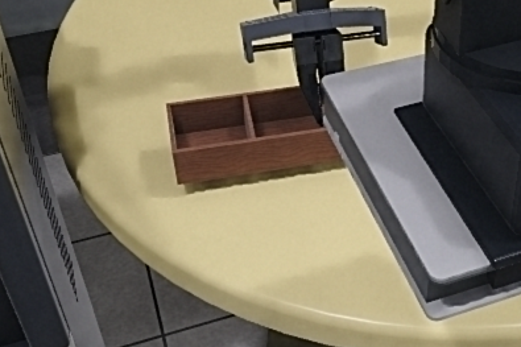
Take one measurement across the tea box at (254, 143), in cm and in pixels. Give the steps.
True size ≈ 8.5 cm
Opposite edges: (247, 92), (259, 172)
Apparent size = √((259 - 247)² + (172 - 92)²) = 81 px
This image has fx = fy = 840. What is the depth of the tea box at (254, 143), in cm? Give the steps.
Depth = focal length · true size / apparent size = 840 · 8.5 / 81 = 88.1 cm
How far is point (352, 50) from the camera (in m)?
1.087
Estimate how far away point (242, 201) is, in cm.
88.1
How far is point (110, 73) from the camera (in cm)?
104.2
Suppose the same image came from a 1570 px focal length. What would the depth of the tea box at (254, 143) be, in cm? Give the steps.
Depth = focal length · true size / apparent size = 1570 · 8.5 / 81 = 164.8 cm
